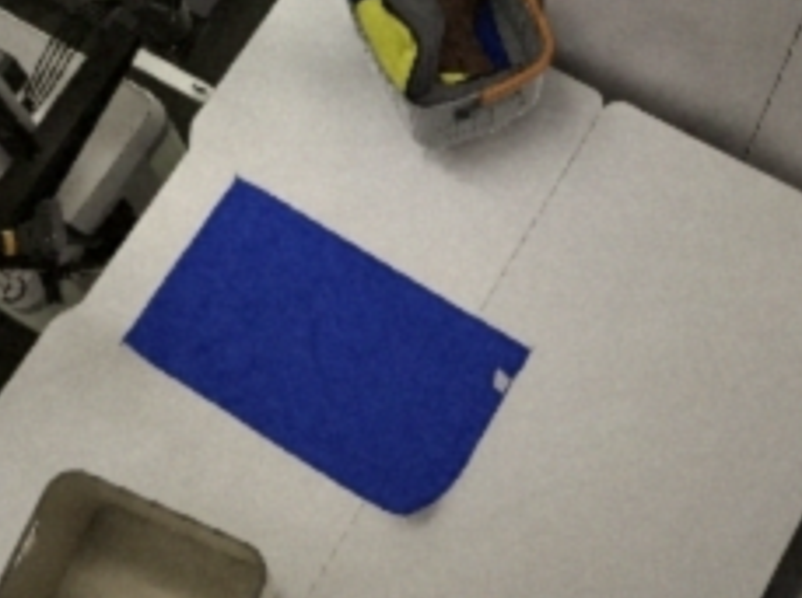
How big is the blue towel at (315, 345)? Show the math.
Real span ~ 58.0 cm
Edges: (175, 263), (479, 441)
Span in the image = sqrt((479 - 175)**2 + (441 - 263)**2) = 352 px
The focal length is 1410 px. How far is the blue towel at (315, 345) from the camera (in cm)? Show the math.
Depth = focal length * real span / span in the image = 1410 * 58.0 / 352 = 232.3 cm
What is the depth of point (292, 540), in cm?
216.0
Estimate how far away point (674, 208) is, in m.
2.309
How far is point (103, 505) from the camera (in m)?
2.196
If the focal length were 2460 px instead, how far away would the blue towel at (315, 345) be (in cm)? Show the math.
Depth = focal length * real span / span in the image = 2460 * 58.0 / 352 = 405.3 cm
